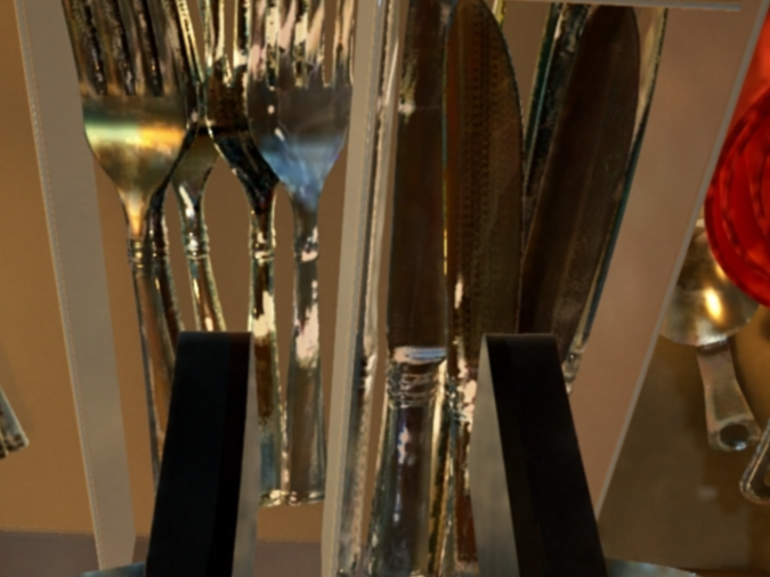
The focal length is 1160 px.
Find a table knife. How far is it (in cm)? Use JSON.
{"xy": [546, 289], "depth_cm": 31.0}
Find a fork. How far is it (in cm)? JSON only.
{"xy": [319, 128], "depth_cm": 29.2}
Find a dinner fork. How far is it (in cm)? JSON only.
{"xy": [147, 154], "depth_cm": 29.1}
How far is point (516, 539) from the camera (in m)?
0.094
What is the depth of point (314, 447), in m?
0.372
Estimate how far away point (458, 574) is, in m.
0.380
